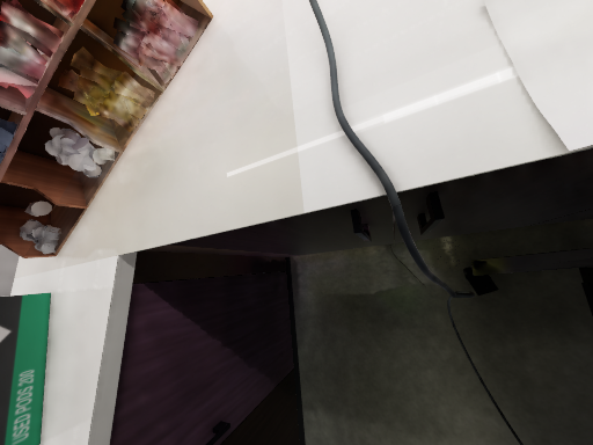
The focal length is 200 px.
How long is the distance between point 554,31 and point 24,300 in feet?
3.079

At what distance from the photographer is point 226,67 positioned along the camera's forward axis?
352 millimetres

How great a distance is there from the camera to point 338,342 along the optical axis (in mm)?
994

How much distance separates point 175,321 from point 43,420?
276mm

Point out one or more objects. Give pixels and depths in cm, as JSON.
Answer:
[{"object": "power cord", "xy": [334, 77], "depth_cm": 23.6}]

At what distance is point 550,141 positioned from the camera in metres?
0.156

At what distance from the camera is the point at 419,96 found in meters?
0.204

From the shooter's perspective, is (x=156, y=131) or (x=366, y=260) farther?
(x=366, y=260)

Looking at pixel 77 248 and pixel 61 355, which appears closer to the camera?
pixel 61 355

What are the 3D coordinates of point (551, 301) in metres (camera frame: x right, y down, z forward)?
(0.903, 0.280, 0.715)

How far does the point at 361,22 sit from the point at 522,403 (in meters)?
1.213

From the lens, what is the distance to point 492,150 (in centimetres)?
17.1

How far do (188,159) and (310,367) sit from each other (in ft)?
3.663

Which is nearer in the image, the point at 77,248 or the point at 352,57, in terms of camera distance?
the point at 352,57

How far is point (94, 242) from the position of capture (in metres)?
0.449

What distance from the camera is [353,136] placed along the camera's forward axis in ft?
0.700

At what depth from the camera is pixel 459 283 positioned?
0.834 meters

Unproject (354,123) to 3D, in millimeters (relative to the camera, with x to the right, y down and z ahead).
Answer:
(66, -112, 229)
